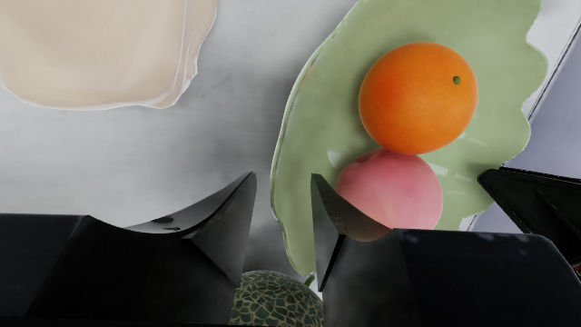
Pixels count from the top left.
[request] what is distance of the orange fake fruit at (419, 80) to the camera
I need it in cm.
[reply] 14.7 cm
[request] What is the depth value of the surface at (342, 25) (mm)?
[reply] 117 mm
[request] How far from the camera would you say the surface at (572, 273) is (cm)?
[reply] 3.1 cm
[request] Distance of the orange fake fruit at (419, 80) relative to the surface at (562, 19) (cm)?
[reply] 28.5 cm
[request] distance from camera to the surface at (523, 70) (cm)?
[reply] 19.1 cm
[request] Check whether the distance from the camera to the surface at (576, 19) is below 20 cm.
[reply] no
